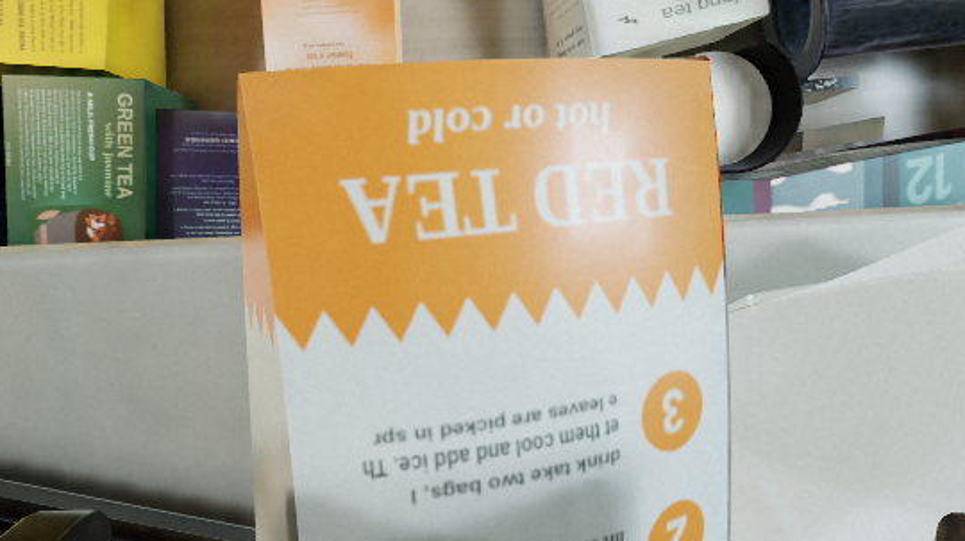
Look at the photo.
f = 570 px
For the fingers to line up with the spot at (x=704, y=195), the hand should shift 32 millimetres right.
In the gripper's forward direction, the gap from the tips to the spot at (x=704, y=195) measures 16 millimetres.
To line up on the spot at (x=704, y=195), the camera view shows the gripper should go up.
